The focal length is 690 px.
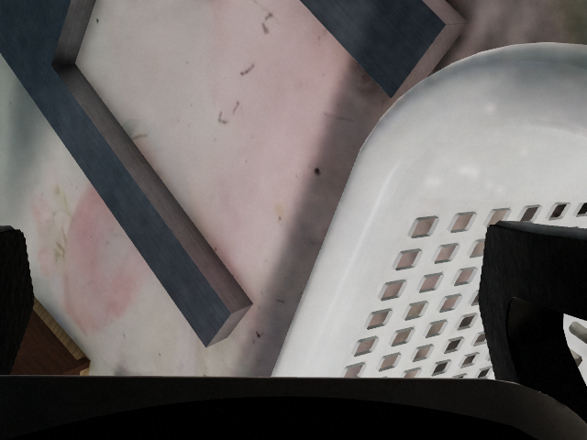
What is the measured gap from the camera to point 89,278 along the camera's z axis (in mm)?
463

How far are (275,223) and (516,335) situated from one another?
0.248 m

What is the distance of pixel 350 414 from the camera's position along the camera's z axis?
19mm

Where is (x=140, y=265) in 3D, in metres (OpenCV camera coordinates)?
(-0.093, 0.028, 0.418)

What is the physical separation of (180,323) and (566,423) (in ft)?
1.307

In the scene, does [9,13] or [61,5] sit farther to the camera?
[9,13]

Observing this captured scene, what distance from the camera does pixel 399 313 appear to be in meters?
0.190

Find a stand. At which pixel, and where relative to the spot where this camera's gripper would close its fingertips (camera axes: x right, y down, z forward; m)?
(75, 109), offset (-0.120, -0.070, 0.297)

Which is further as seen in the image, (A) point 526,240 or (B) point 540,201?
(B) point 540,201

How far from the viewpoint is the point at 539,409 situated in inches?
0.69

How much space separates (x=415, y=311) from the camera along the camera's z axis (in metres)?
0.288

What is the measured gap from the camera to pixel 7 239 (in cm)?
9.2

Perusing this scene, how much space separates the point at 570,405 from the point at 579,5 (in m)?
0.174

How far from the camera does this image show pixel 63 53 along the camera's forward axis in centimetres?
40.0

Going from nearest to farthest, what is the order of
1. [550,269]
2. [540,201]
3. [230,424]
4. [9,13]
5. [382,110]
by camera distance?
[230,424] < [550,269] < [540,201] < [382,110] < [9,13]

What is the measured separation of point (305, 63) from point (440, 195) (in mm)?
150

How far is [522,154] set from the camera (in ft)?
0.524

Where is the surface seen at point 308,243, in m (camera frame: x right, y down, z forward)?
(0.007, 0.011, 0.320)
